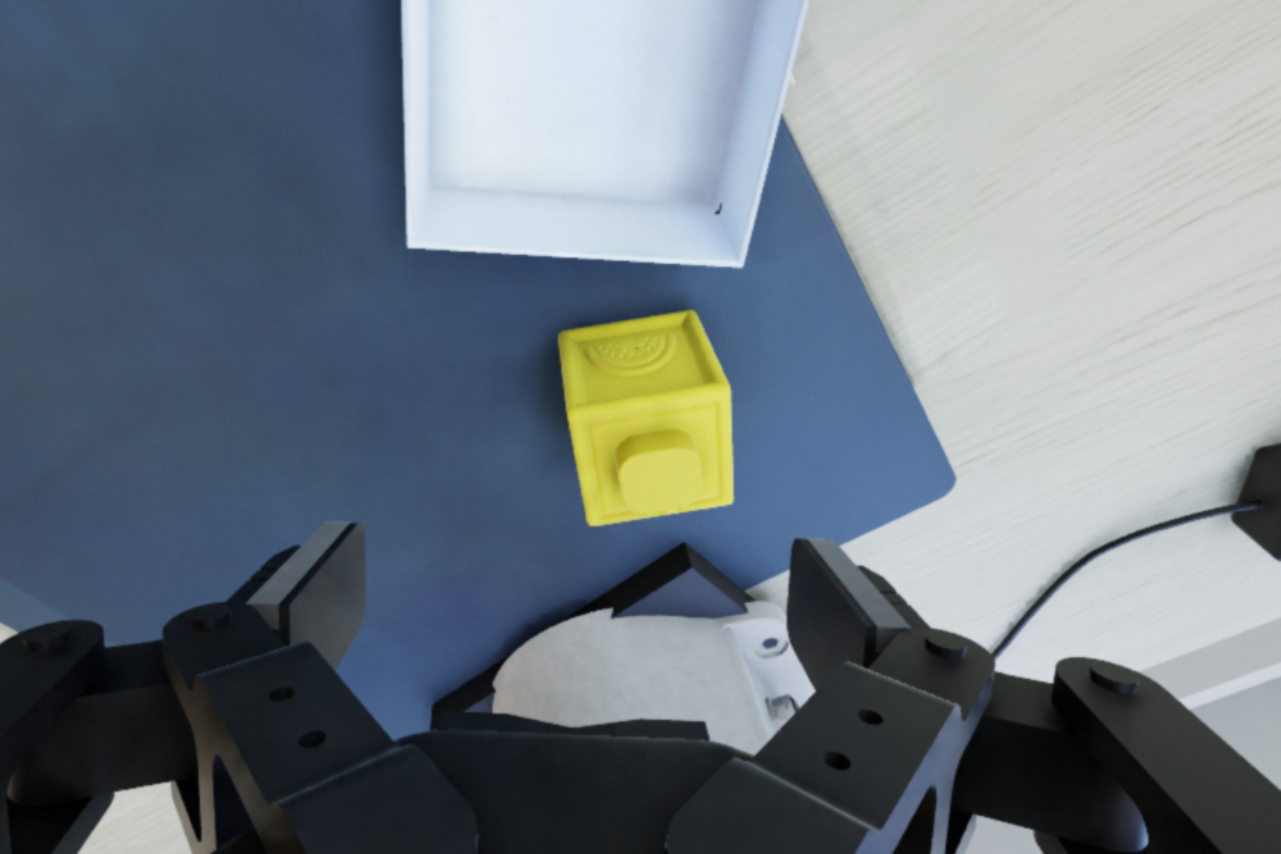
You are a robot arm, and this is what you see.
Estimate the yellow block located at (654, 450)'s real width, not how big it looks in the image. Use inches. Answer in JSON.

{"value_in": 2.0}

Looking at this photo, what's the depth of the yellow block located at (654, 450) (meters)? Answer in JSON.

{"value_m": 0.221}

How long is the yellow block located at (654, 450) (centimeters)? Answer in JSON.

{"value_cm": 7.1}

